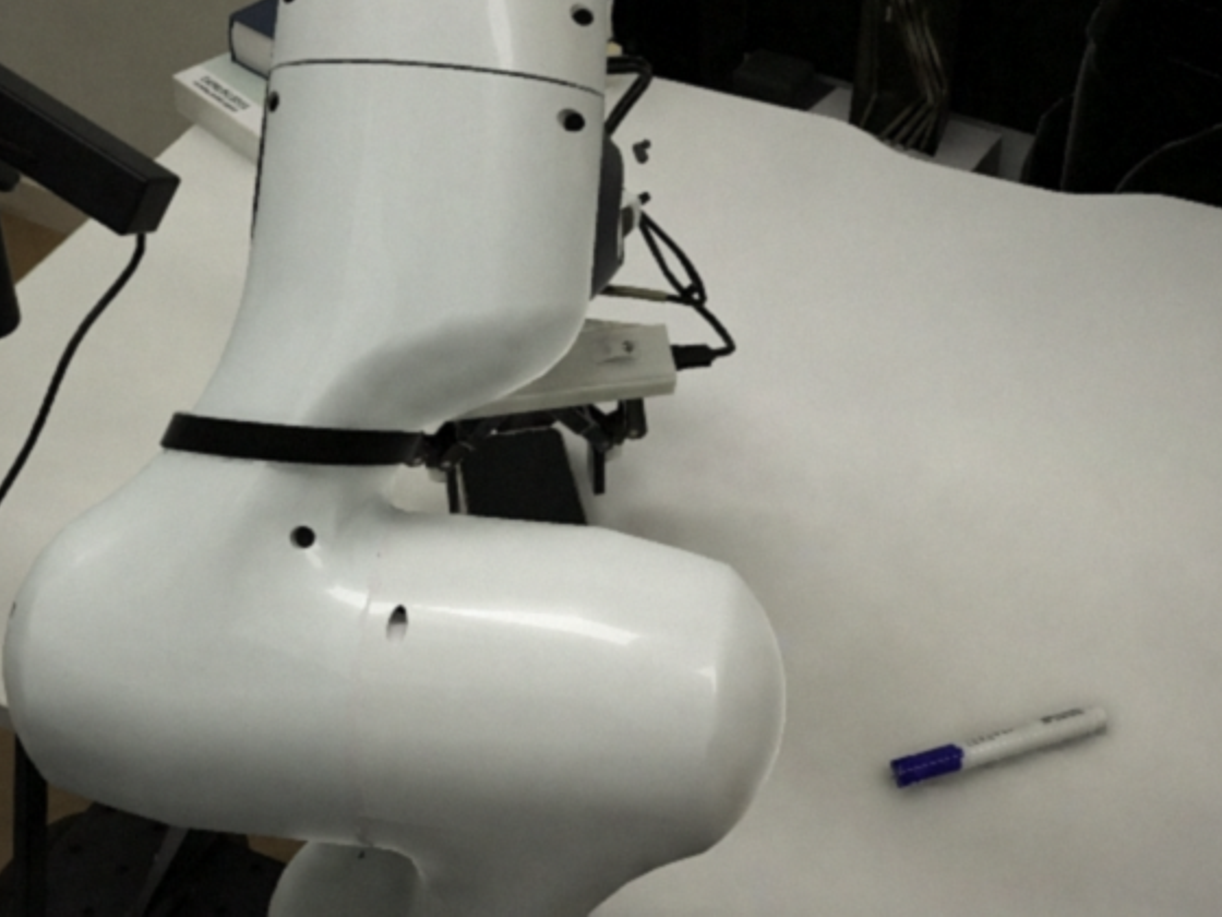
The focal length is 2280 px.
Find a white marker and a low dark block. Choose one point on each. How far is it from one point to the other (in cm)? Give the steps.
White marker: pixel (998, 743), depth ~ 127.6 cm
Low dark block: pixel (793, 75), depth ~ 217.1 cm
Offset in the image plane ~ 50.0 cm
Depth offset = 217.1 - 127.6 = 89.5 cm
Straight-line distance = sqrt(offset in the image plane**2 + depth offset**2) = sqrt(50.0**2 + 89.5**2) = 102.5 cm
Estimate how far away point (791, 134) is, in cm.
179.9
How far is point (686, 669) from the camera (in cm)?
69.6
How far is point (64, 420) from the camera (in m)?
1.532
